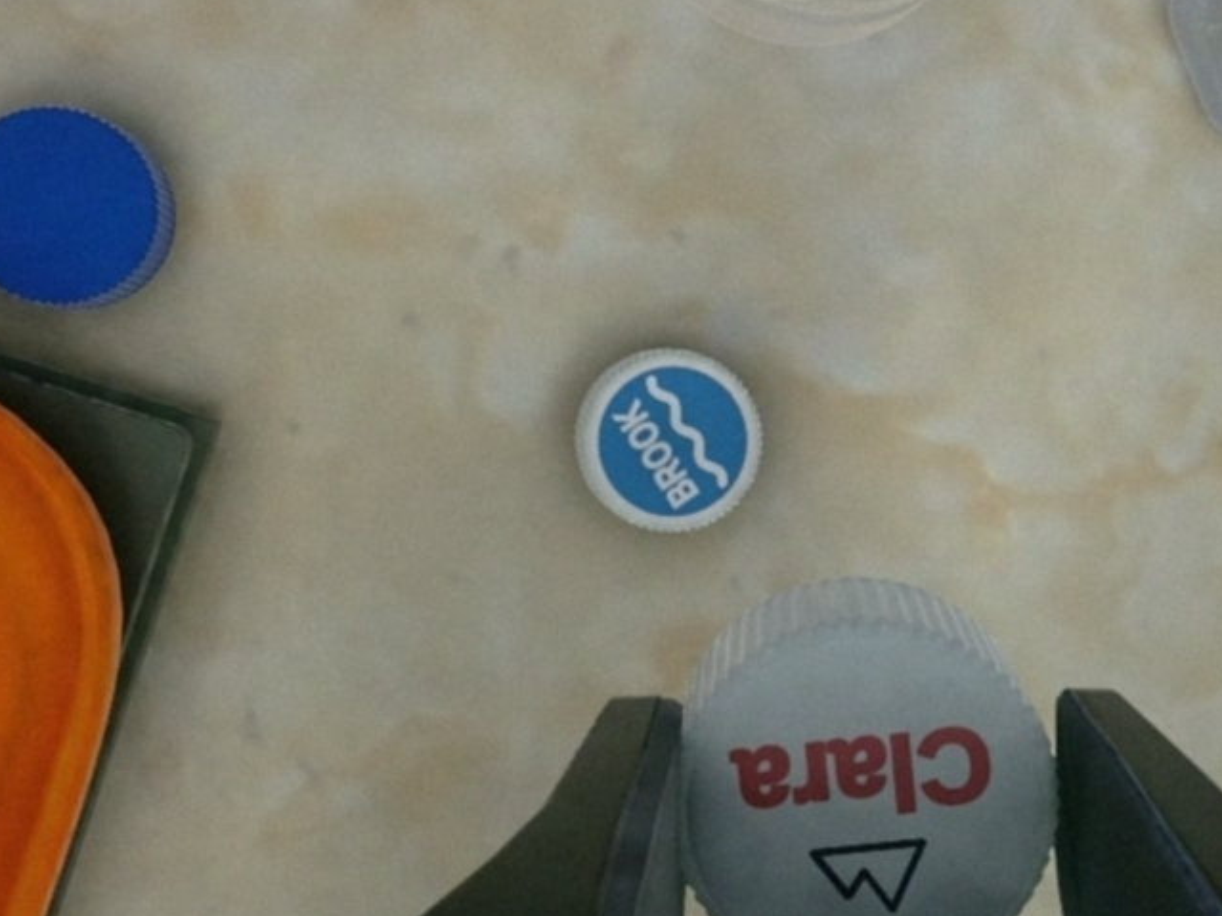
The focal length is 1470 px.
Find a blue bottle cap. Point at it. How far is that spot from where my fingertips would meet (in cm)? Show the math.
Where the fingertips would meet: at (852, 868), depth ~ 12.3 cm
Blue bottle cap: at (37, 167), depth ~ 22.1 cm
Forward = object depth - fingertip depth = 22.1 - 12.3 = 9.8 cm
Right of the fingertips ~ -11.5 cm
Down from the fingertips ~ -7.8 cm
Total distance = sqrt(forward**2 + right**2 + down**2) = sqrt(9.8**2 + (-11.5)**2 + (-7.8)**2) = 17.0 cm
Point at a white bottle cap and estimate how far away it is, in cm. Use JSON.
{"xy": [829, 851], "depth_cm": 11.2}
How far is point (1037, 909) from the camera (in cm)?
26.9
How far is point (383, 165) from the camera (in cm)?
24.1
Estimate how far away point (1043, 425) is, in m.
0.264
